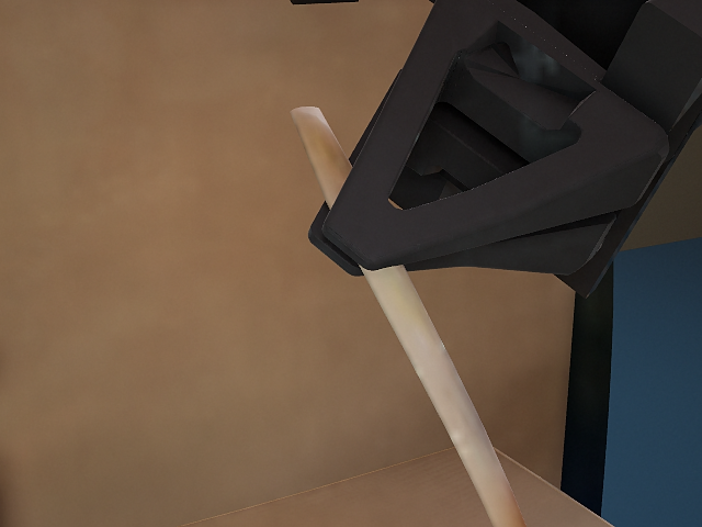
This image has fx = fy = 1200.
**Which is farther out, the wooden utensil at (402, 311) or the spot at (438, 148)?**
spot at (438, 148)

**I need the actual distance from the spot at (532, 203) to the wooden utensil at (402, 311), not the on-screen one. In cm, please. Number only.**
4.1

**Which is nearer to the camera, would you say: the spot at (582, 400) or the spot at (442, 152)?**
spot at (442, 152)

